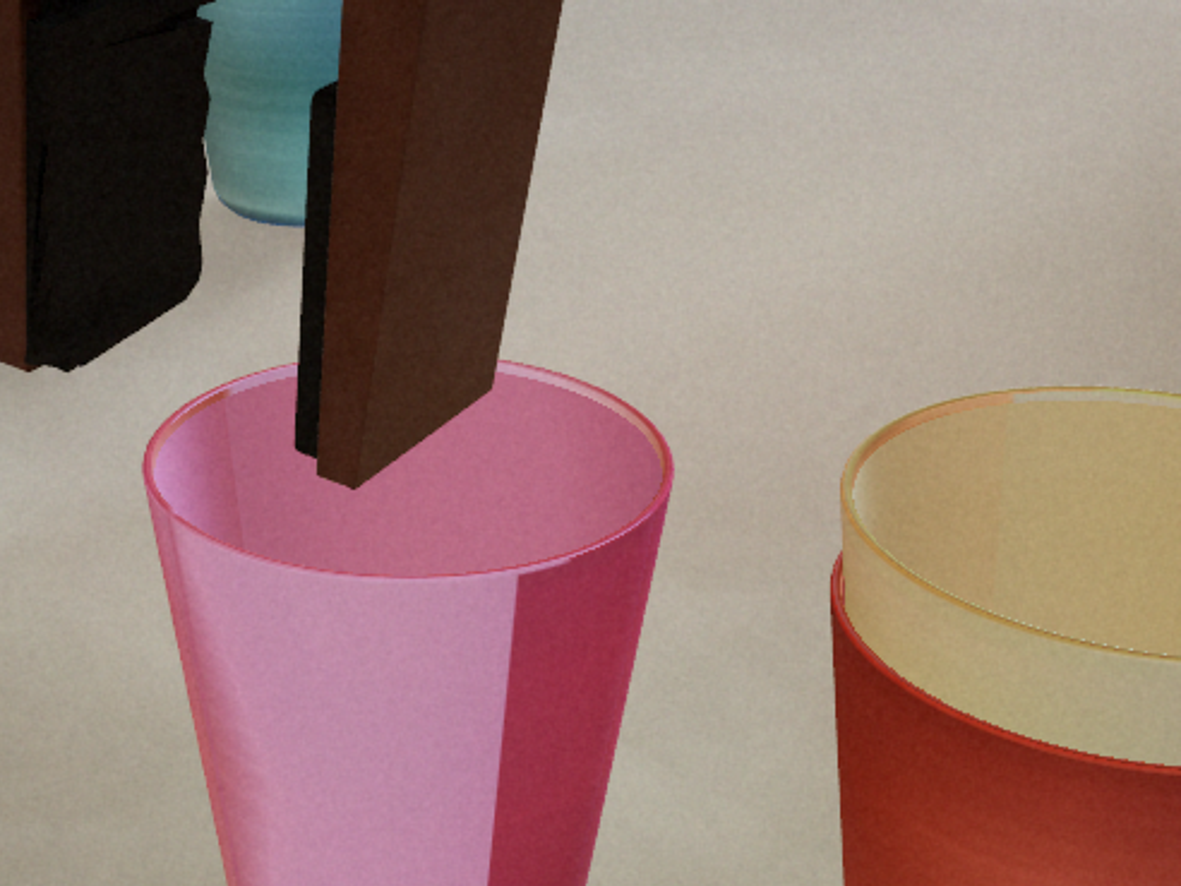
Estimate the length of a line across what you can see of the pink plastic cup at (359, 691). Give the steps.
Physical size ≈ 6.3 cm
Edge pixels: (187, 693), (628, 688)
Size in the image = sqrt((628 - 187)^2 + (693 - 688)^2) = 441 px
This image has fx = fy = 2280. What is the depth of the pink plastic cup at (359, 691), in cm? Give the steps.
Distance = focal length * physical size / size in the image = 2280 * 6.3 / 441 = 32.6 cm
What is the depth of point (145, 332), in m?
0.59
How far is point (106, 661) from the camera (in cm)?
44.0
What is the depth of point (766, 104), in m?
0.77
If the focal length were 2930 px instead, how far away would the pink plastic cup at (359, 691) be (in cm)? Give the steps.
Distance = focal length * physical size / size in the image = 2930 * 6.3 / 441 = 41.9 cm
